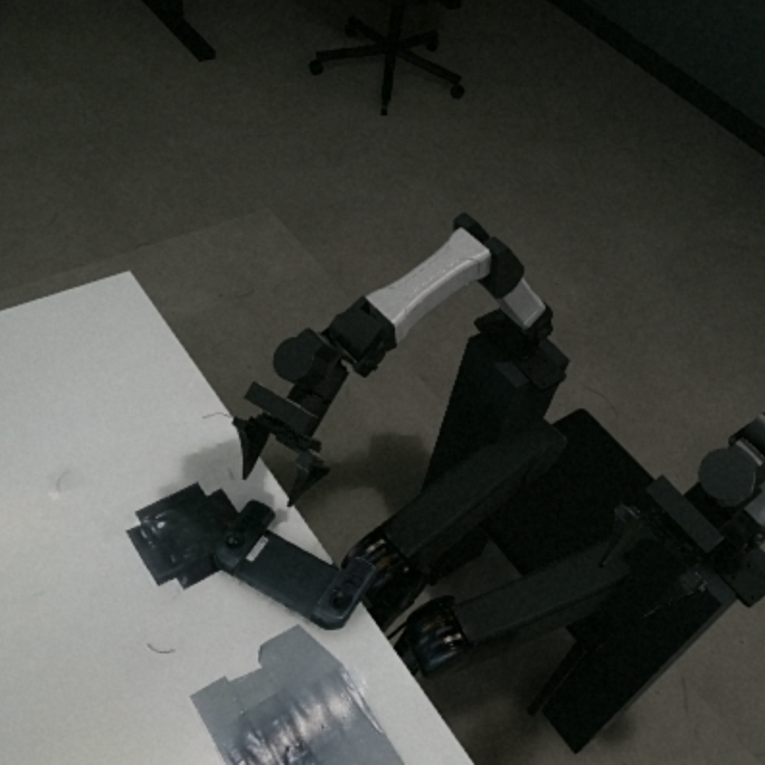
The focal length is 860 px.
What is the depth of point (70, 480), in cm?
128.5
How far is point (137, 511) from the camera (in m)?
1.270
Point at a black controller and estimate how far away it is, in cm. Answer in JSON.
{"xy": [332, 598], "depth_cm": 120.7}
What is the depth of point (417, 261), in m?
2.879
